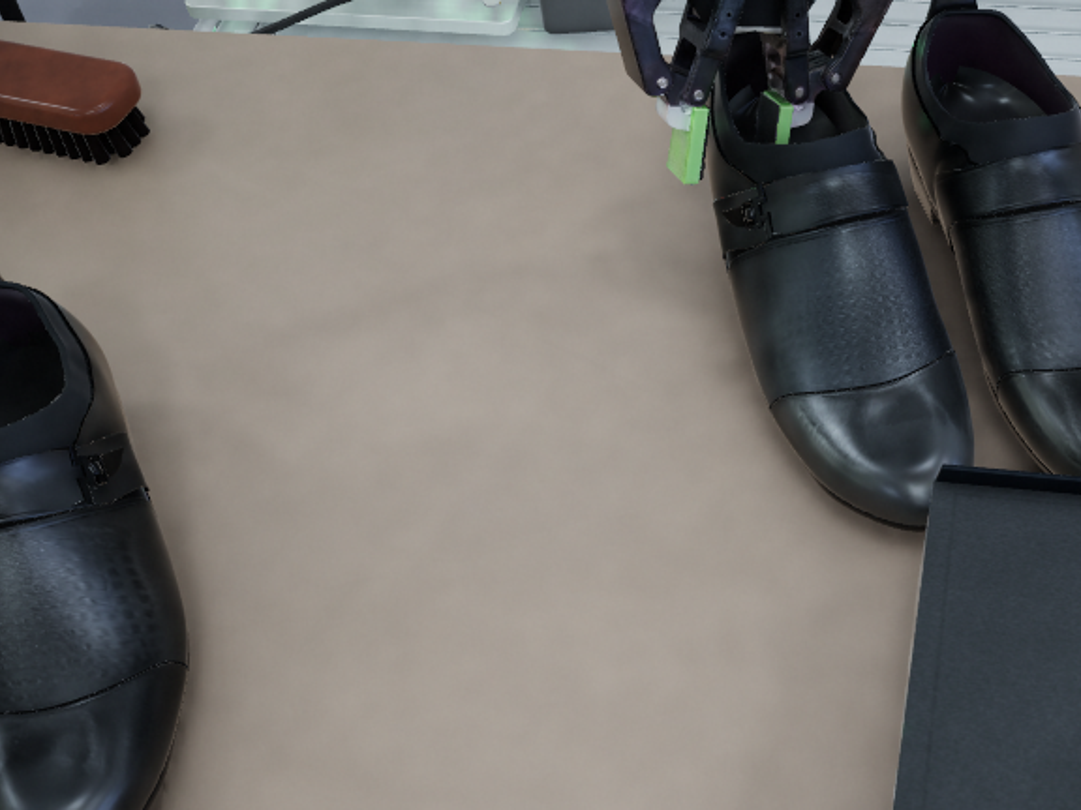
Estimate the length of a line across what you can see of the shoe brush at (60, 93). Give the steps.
Physical span ≈ 5.8 cm
Opposite edges: (49, 153), (68, 52)
Apparent span = sqrt((68 - 49)^2 + (153 - 52)^2) = 103 px
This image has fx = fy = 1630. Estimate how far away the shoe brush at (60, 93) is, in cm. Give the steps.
Distance = focal length * physical span / apparent span = 1630 * 5.8 / 103 = 91.8 cm
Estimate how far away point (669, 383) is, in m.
0.779
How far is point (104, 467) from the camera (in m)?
0.679
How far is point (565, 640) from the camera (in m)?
0.686
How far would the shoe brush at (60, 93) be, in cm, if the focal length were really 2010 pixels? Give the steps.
Distance = focal length * physical span / apparent span = 2010 * 5.8 / 103 = 113.2 cm
